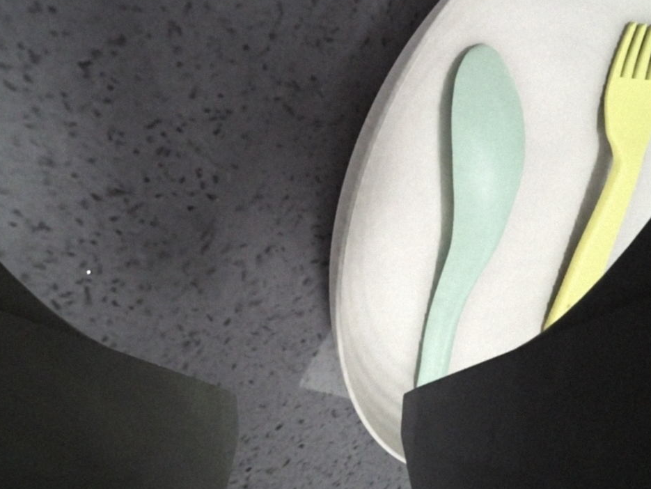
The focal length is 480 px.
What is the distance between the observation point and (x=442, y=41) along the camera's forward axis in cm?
15.1

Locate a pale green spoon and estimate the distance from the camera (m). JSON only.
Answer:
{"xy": [487, 76], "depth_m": 0.154}

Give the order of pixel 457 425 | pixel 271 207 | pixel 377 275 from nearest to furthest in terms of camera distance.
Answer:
1. pixel 457 425
2. pixel 271 207
3. pixel 377 275

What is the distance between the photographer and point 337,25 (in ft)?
0.46

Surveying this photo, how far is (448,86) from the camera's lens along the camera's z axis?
162 mm

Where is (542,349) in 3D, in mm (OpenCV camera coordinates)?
(19, 9, 43)

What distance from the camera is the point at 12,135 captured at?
0.11m

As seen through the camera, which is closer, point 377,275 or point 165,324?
point 165,324

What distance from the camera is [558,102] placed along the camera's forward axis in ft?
0.63

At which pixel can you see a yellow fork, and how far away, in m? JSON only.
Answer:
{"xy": [630, 138], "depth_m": 0.203}

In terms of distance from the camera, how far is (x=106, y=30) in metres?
0.11

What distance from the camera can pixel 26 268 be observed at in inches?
4.81

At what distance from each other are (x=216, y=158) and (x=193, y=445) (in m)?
0.08

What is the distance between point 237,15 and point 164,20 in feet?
0.06

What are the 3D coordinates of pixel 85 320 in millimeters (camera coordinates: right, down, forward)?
(-67, 21, 134)

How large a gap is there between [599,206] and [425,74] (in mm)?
113

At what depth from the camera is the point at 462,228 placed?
168mm

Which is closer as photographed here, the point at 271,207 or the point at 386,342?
the point at 271,207

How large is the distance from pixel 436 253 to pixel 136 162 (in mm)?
114
